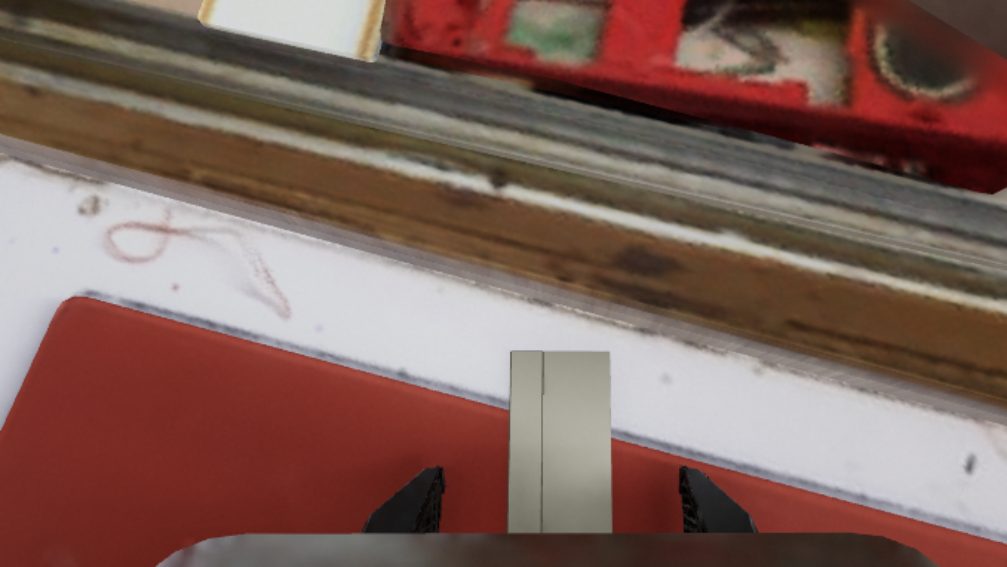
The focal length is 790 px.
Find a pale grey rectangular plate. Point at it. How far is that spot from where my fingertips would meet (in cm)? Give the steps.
Where the fingertips would meet: at (553, 474), depth: about 13.9 cm
Pale grey rectangular plate: at (556, 386), depth: about 15.2 cm
Forward = object depth - fingertip depth = 15.2 - 13.9 = 1.3 cm
Right of the fingertips: about 0.0 cm
Down from the fingertips: about -1.3 cm
Straight-line distance = sqrt(forward^2 + right^2 + down^2) = sqrt(1.3^2 + 0.0^2 + (-1.3)^2) = 1.8 cm
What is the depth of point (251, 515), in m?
0.147
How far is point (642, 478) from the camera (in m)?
0.149
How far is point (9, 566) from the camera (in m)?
0.144
